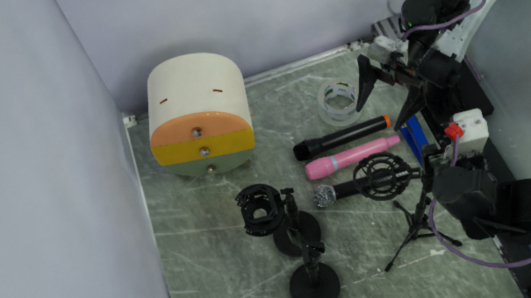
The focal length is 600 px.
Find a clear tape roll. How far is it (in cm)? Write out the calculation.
Pixel: (323, 96)
Edges: (335, 78), (342, 126)
Span in the image = sqrt((342 - 335)^2 + (126 - 78)^2) = 49 px
Actual span: about 12.2 cm
Distance from the camera = focal length * actual span / span in the image = 600 * 12.2 / 49 = 149.4 cm
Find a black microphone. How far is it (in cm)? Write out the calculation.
Pixel: (367, 128)
Edges: (319, 145), (389, 119)
Span in the image = sqrt((389 - 319)^2 + (145 - 119)^2) = 75 px
Actual span: about 18.3 cm
Distance from the camera = focal length * actual span / span in the image = 600 * 18.3 / 75 = 146.4 cm
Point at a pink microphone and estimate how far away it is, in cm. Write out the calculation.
Pixel: (328, 166)
Edges: (306, 174), (397, 134)
Span in the image = sqrt((397 - 306)^2 + (174 - 134)^2) = 99 px
Actual span: about 24.0 cm
Distance from the camera = focal length * actual span / span in the image = 600 * 24.0 / 99 = 145.5 cm
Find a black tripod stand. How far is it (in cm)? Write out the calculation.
Pixel: (362, 191)
Edges: (357, 189), (407, 163)
Span in the image = sqrt((407 - 357)^2 + (189 - 163)^2) = 56 px
Actual span: about 10.1 cm
Distance from the camera = focal length * actual span / span in the image = 600 * 10.1 / 56 = 108.2 cm
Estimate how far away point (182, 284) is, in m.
1.348
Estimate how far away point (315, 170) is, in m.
1.393
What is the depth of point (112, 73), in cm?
147.8
